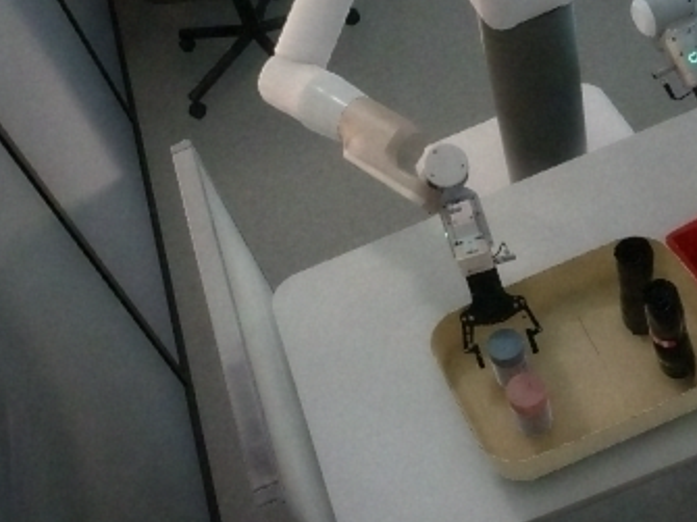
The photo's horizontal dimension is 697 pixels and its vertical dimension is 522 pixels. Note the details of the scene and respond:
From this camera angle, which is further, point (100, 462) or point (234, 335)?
point (100, 462)

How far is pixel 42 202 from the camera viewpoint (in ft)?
6.103

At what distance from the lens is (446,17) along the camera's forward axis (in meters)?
3.071

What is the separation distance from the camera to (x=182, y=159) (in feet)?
4.844

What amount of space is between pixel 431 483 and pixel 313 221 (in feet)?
4.734

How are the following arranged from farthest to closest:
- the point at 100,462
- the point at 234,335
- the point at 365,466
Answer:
1. the point at 100,462
2. the point at 365,466
3. the point at 234,335

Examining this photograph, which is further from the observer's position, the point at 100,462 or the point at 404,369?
the point at 100,462

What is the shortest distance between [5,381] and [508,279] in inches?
29.36

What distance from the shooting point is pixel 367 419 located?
140.5 cm

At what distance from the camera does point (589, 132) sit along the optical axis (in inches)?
89.09

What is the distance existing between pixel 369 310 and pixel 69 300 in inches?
24.08

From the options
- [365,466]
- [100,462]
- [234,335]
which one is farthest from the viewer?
[100,462]

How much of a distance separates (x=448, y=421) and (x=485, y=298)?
182 mm

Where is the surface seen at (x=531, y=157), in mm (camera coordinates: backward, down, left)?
(-1968, -209, -364)

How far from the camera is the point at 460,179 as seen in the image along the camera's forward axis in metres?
1.300

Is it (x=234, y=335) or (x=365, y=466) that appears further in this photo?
(x=365, y=466)

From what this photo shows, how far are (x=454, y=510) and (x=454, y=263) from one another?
1.309 ft

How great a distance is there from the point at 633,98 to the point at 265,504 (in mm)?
1913

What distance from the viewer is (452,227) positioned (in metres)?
1.320

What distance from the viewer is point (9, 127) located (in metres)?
1.835

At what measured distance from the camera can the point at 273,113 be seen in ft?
9.897

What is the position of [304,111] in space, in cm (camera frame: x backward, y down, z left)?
(-144.3, -22.3, 6.5)

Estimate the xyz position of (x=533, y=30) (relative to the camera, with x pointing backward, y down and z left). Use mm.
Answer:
(-1692, -400, -320)
